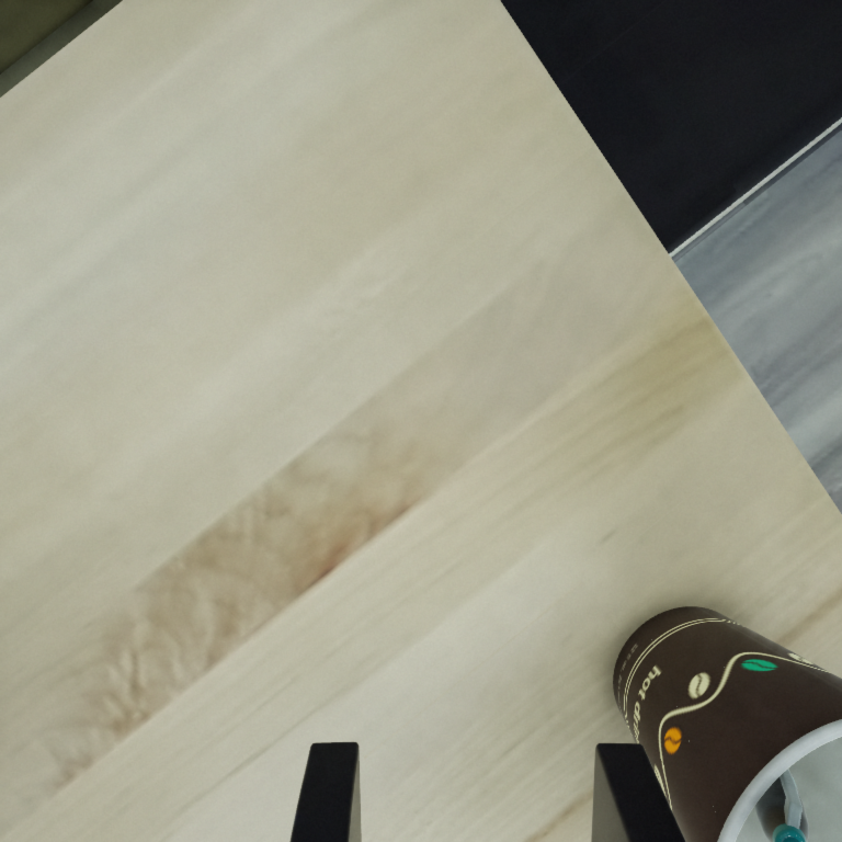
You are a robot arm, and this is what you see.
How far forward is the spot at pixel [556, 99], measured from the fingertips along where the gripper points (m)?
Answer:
~0.176m
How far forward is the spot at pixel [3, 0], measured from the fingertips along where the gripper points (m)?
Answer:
~0.253m
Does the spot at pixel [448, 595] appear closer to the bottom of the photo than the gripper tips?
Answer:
no
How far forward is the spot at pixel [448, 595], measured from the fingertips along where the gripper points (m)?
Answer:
~0.167m
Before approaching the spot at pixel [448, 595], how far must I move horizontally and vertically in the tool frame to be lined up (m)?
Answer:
0.002m to the right, then 0.039m down
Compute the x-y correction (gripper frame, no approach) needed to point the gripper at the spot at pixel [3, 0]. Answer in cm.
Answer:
19.1cm to the left, then 20.0cm up
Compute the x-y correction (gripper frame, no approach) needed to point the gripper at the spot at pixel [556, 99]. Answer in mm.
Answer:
39mm to the right, then 143mm up
